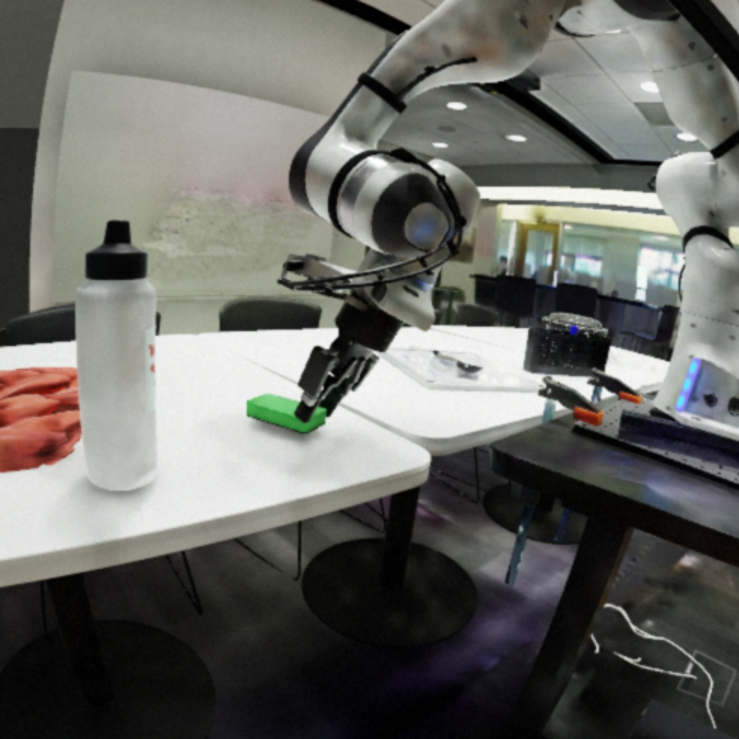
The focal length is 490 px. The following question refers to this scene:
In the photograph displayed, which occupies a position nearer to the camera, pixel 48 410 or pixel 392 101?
pixel 392 101

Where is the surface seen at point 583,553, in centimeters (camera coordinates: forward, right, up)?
(71.0, 35.6, -29.6)

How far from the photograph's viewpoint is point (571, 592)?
724 mm

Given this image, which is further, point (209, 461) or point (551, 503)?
point (551, 503)

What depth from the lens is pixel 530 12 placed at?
1.230ft

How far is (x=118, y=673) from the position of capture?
2.898 feet

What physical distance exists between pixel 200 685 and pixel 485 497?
149.4 cm

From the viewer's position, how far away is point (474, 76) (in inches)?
17.48

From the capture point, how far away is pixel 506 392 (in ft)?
3.179

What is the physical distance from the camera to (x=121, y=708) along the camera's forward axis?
0.786 m

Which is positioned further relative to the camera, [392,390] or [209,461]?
[392,390]

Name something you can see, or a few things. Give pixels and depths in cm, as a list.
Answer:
- green eraser [258,405]: 63.7 cm
- red cloth [21,431]: 49.0 cm
- water bottle [118,325]: 38.9 cm
- black container [584,345]: 121.3 cm

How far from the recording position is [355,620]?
4.038 feet

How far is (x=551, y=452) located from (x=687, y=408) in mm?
216

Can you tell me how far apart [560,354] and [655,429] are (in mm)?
671

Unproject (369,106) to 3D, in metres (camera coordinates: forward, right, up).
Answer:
(0.482, 0.003, 0.290)

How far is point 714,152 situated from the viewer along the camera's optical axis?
0.472m

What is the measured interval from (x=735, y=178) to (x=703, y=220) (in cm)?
8.6
